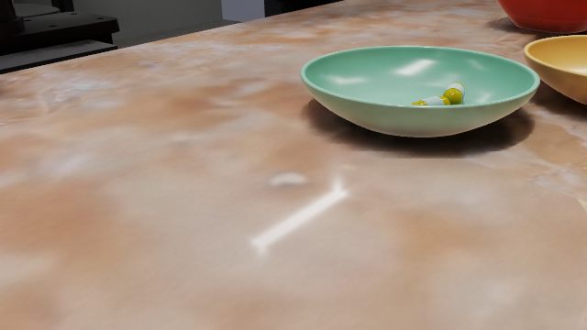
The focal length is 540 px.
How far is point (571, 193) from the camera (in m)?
0.171
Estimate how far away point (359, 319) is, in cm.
12.0
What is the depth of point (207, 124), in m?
0.236
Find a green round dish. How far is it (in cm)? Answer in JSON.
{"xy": [394, 83], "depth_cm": 26.9}
